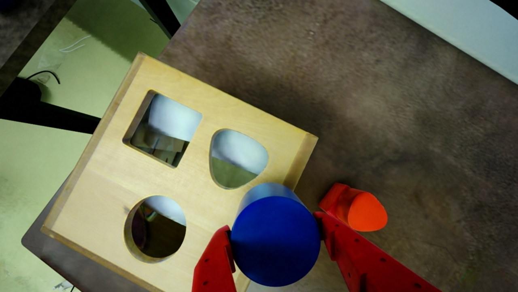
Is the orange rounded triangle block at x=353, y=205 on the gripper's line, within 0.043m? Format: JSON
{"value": false}
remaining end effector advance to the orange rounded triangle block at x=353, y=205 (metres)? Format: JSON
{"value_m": 0.086}
